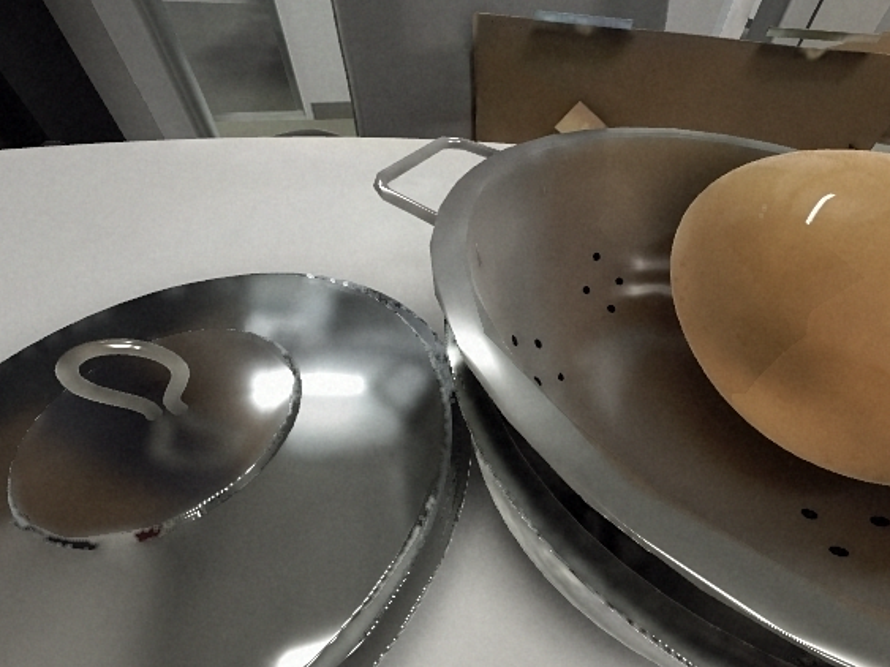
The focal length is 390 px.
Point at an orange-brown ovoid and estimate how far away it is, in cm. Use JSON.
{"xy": [860, 378], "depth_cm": 4.6}
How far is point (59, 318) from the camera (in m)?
0.088
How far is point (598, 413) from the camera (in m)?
0.076
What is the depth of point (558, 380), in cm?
7.8
